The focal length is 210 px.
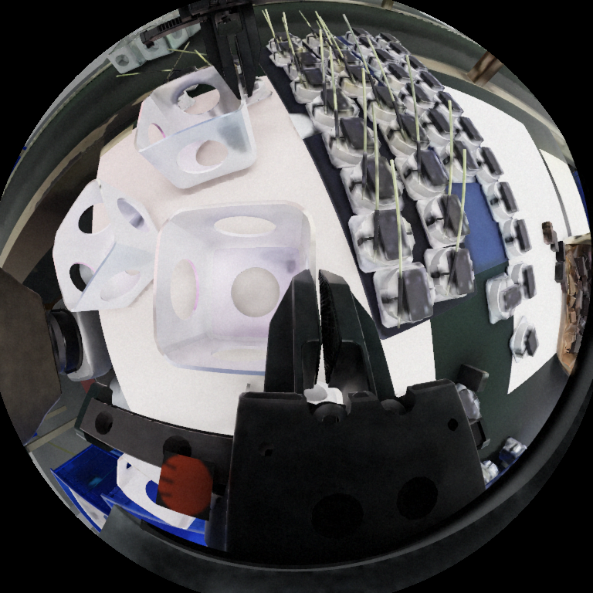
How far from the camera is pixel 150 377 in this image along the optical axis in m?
0.172

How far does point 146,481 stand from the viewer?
0.425 ft

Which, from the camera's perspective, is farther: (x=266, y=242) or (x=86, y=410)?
(x=266, y=242)

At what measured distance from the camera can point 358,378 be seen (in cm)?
5.2

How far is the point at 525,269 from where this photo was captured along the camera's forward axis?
0.474 ft

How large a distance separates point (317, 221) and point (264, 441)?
169mm

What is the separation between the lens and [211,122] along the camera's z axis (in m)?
0.092

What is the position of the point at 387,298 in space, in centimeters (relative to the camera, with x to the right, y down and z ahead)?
(6.8, 0.1, 14.9)

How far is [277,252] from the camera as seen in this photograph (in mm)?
165

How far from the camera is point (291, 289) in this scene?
0.262 feet

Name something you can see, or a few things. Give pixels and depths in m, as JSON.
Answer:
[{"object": "electrical module", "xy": [425, 174], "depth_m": 0.143}, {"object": "white housing", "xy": [176, 240], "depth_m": 0.109}]

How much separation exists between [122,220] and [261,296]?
123 mm

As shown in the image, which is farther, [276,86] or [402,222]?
[276,86]

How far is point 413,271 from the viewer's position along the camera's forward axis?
0.458 feet

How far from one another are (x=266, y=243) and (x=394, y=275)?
101 mm

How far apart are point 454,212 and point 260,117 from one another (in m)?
0.210

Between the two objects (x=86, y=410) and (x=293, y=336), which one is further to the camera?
(x=293, y=336)

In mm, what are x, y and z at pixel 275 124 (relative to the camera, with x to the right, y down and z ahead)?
(-22, -174, 168)
